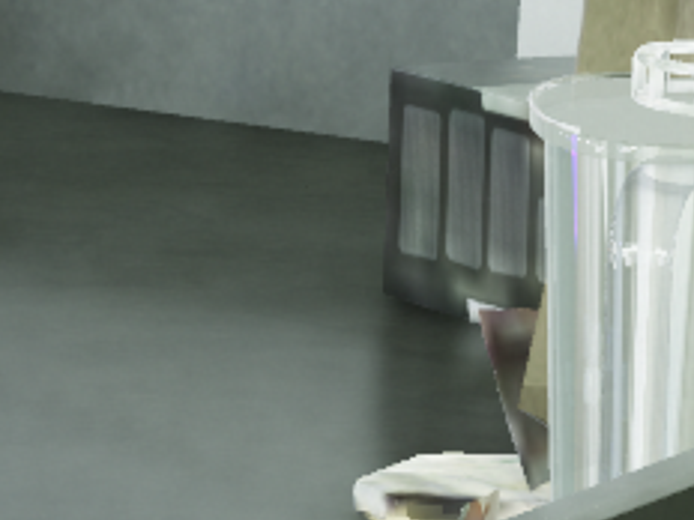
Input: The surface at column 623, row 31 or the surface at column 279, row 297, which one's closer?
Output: the surface at column 623, row 31
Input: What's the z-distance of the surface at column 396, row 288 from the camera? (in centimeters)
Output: 345 cm
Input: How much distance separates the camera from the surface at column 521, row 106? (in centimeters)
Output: 337 cm
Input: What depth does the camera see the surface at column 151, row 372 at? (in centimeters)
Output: 328 cm
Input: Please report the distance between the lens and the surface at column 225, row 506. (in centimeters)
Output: 305 cm
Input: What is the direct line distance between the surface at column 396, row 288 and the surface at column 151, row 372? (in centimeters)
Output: 19 cm
